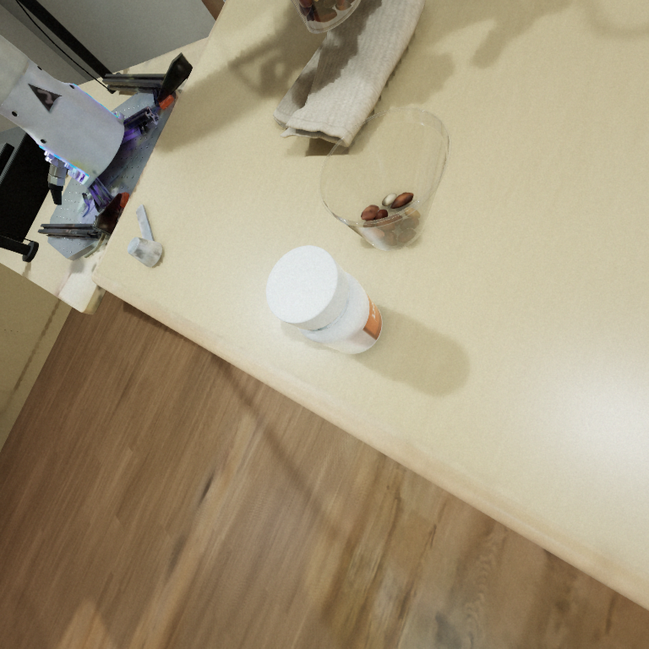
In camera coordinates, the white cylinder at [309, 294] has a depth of 5.0 inches.
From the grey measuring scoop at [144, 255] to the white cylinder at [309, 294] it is 13.8 inches.
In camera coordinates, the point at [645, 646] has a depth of 22.3 inches.
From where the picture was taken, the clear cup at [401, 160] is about 7.8 inches away.
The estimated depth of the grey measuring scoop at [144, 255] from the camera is 14.0 inches.
